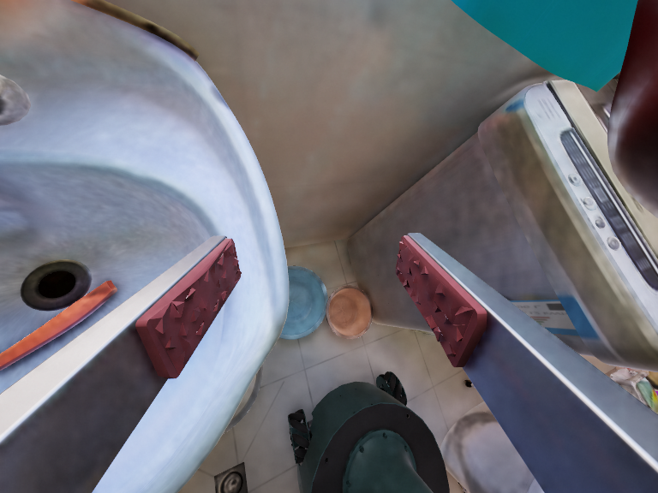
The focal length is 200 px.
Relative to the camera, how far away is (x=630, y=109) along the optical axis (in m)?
0.085

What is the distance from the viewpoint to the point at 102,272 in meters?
0.264

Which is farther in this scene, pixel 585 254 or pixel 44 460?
pixel 585 254

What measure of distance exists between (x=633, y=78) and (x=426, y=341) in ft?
3.961

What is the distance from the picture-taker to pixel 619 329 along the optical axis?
0.927ft

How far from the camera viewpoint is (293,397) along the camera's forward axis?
829mm

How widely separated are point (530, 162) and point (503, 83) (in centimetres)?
15.2

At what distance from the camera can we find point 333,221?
80.1 centimetres

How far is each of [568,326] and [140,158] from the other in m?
0.641

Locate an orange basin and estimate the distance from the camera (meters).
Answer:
[354, 323], 0.972 meters

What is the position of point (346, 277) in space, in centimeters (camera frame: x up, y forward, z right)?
(-16.4, 104.6, 9.2)

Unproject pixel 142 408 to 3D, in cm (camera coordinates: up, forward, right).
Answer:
(-3.0, 3.7, -3.5)

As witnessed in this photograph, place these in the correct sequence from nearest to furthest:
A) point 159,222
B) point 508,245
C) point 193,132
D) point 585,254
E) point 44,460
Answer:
1. point 44,460
2. point 193,132
3. point 159,222
4. point 585,254
5. point 508,245

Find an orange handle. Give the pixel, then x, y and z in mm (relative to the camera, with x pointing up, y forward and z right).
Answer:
(19,349), at (-110, 212, -329)

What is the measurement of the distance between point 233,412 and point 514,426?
20.3 cm

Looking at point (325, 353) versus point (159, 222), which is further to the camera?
point (325, 353)

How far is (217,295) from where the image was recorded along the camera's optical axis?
60 mm

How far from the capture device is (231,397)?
0.166 meters

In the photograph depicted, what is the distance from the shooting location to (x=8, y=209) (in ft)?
0.675
